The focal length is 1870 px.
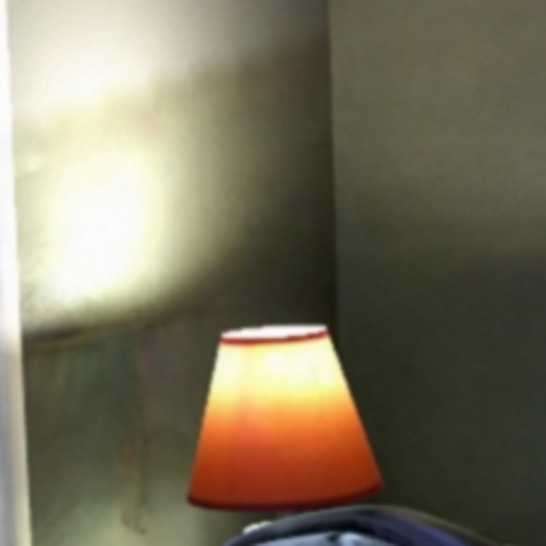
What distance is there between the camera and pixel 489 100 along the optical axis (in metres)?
2.475

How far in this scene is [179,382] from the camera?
7.169 feet

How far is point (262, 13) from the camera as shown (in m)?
2.371

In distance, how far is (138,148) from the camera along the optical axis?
2097 millimetres

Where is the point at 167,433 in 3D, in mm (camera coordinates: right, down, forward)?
(-122, 186, 2160)

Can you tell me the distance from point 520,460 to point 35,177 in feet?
2.947

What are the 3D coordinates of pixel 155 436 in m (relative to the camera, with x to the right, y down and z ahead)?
(-0.134, 0.186, 2.134)

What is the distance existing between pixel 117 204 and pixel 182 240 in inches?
6.03

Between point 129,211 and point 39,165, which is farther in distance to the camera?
point 129,211

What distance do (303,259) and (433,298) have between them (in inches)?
7.49

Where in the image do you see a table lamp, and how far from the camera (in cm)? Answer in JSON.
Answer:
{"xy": [279, 457], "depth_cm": 186.8}

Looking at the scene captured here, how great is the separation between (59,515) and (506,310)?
0.788 metres

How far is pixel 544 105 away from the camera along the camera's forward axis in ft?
8.022

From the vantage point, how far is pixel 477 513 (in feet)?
8.326

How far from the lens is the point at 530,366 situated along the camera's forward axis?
248.7 cm

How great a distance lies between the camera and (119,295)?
2.060 m
